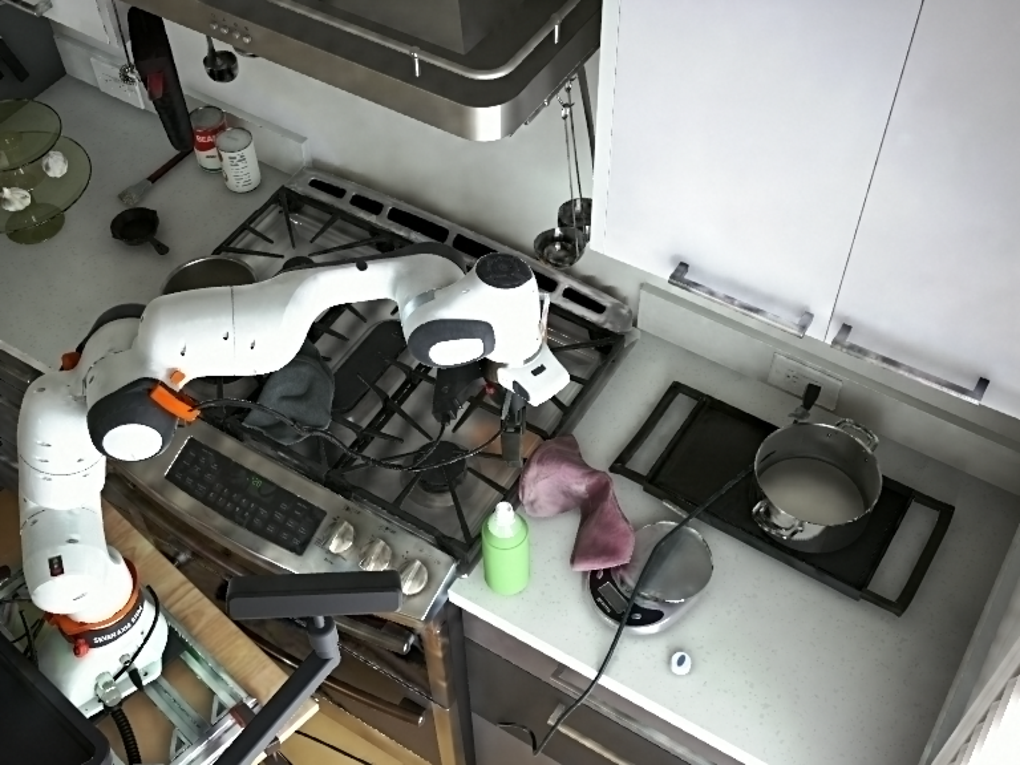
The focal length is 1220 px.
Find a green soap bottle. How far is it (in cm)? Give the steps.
Location: (501, 559)
Opposite edges: (482, 549), (529, 547)
Size in the image = √((529 - 482)² + (549 - 547)²) = 47 px
True size ≈ 7.1 cm
Depth = focal length × true size / size in the image = 1220 × 7.1 / 47 = 184.3 cm
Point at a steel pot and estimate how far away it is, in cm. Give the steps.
Location: (825, 462)
Opposite edges: (750, 485), (881, 485)
Size in the image = 881 - 750 = 131 px
True size ≈ 20.3 cm
Depth = focal length × true size / size in the image = 1220 × 20.3 / 131 = 189.1 cm
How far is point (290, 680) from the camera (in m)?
1.291
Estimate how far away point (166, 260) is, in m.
2.357
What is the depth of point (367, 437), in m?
2.052
